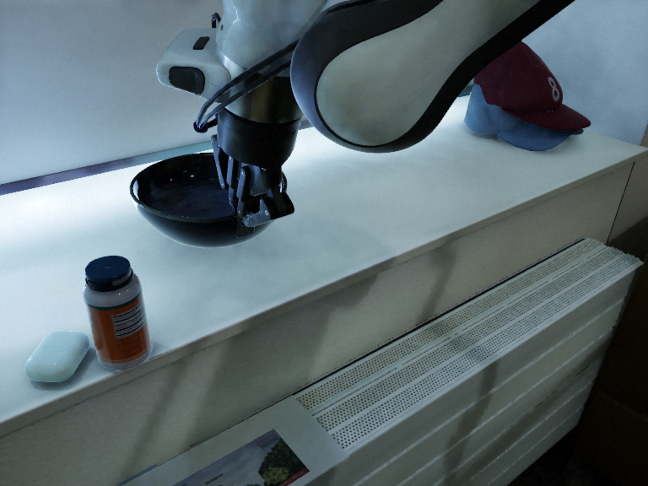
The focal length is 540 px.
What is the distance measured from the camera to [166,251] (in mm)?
710

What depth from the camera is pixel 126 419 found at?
0.571m

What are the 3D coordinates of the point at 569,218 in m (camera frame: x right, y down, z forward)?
(0.468, -0.048, 1.039)

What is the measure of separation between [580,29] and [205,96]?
971mm

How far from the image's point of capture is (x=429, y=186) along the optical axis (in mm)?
906

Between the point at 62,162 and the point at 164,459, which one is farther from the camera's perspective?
the point at 62,162

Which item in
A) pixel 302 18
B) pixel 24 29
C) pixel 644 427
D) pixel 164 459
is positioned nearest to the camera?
pixel 302 18

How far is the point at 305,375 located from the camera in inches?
28.85

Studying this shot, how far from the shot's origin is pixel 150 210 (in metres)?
0.589

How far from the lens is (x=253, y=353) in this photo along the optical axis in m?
0.650

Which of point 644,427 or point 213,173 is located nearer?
point 213,173

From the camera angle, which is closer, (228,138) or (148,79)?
(228,138)

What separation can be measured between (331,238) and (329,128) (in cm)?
41.5

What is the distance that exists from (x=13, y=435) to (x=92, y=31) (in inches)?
20.32

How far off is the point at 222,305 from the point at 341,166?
1.420 feet

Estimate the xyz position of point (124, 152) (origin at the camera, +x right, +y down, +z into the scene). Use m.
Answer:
(-0.303, -0.138, 0.827)

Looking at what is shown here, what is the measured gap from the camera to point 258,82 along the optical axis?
0.400 metres

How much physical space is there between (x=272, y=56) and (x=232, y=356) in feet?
1.209

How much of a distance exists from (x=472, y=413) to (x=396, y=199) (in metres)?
0.348

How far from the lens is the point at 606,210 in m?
1.137

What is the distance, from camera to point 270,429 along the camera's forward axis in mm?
673

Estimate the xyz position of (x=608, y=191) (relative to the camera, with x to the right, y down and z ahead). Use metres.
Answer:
(0.577, -0.105, 1.102)

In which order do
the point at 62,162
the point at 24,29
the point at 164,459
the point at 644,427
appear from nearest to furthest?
the point at 164,459
the point at 24,29
the point at 62,162
the point at 644,427
